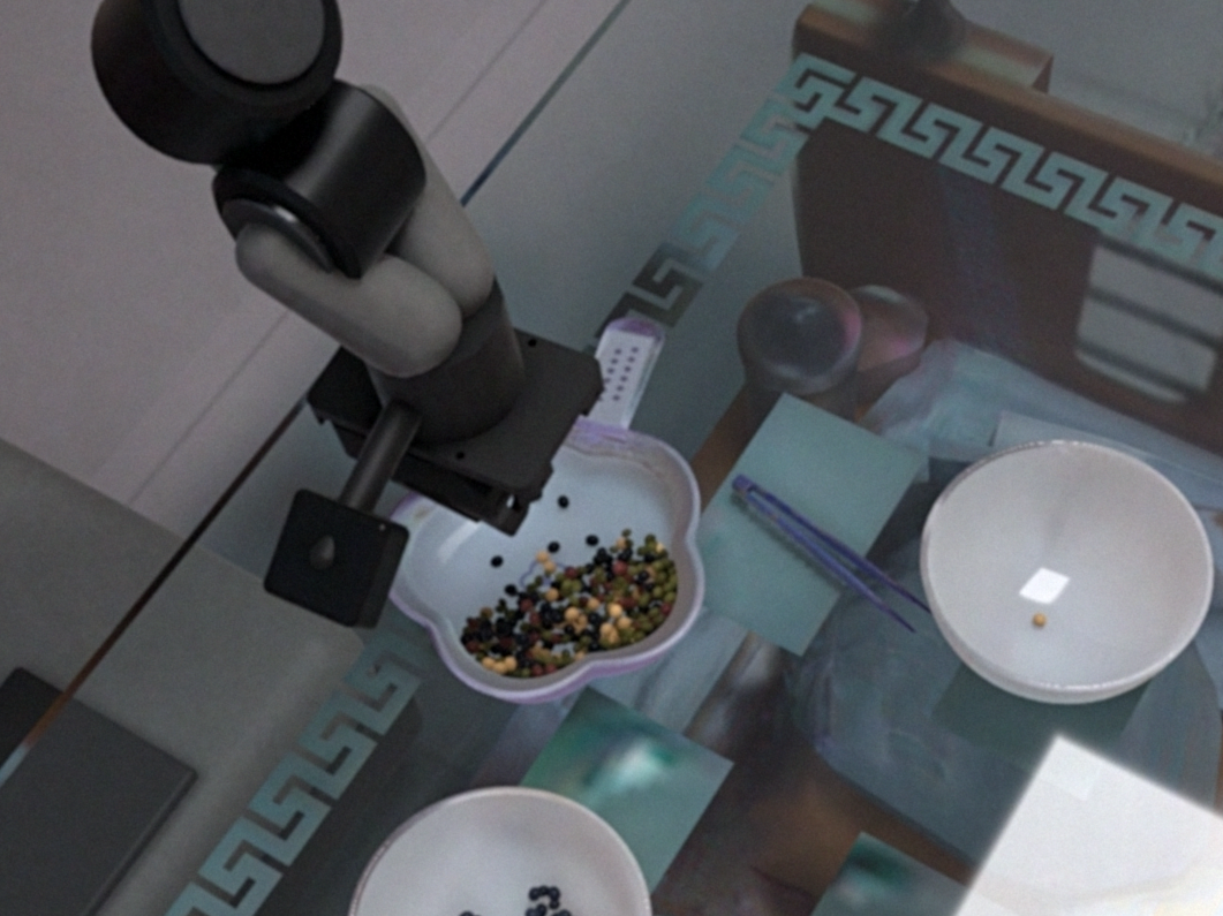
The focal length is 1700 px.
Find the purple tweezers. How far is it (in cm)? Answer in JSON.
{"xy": [853, 558], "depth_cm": 78.4}
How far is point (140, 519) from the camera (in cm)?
114.6
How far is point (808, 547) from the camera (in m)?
0.788
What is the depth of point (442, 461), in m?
0.651
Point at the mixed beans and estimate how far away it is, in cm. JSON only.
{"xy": [529, 653], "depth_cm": 77.2}
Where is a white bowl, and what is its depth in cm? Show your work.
Location: (1109, 603)
Edges: (965, 470), (1162, 667)
Size in pixels = sqrt((1162 - 965)**2 + (667 - 470)**2) = 279 px
Physical size ~ 12.2 cm
Distance = focal length * physical size / size in pixels = 1700 * 12.2 / 279 = 74.3 cm
